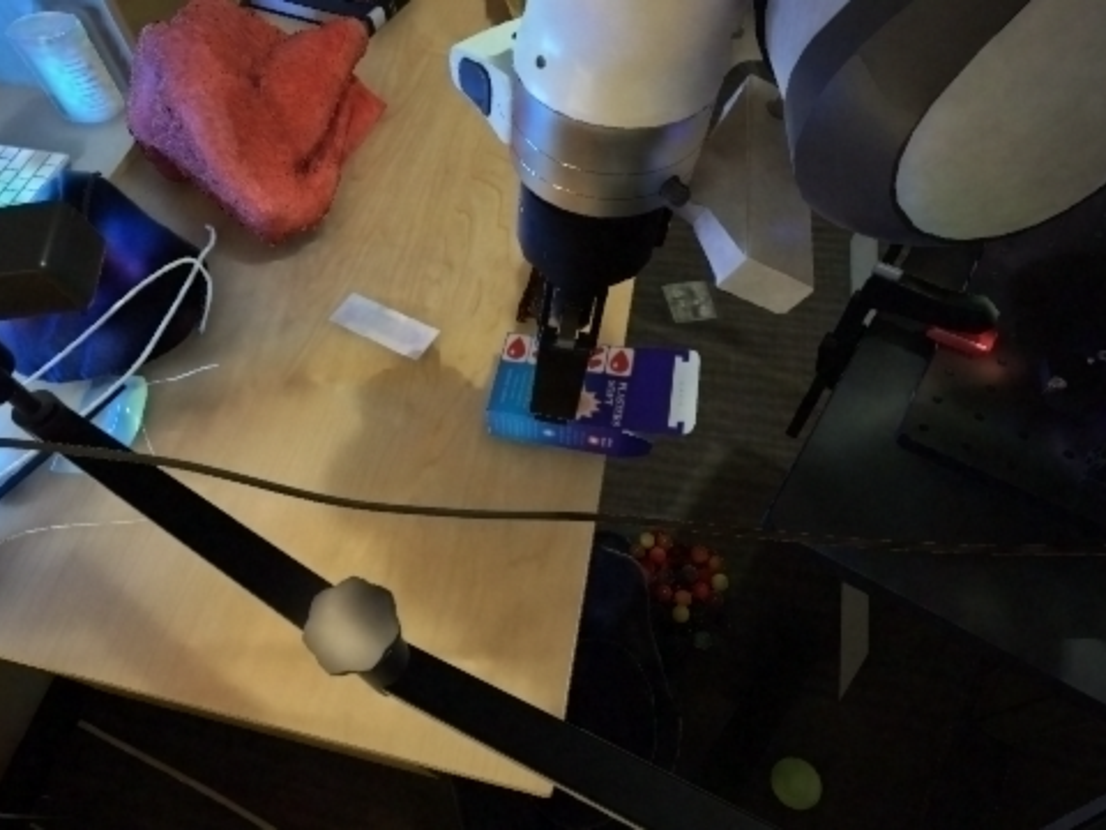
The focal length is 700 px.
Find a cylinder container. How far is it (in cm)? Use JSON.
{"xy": [70, 88], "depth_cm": 73.6}
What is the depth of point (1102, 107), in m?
0.168
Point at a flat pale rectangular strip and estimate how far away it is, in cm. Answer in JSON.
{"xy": [360, 307], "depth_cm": 60.6}
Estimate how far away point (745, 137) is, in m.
0.334
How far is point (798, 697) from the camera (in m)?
1.093
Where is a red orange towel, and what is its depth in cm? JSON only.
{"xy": [250, 84], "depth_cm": 62.4}
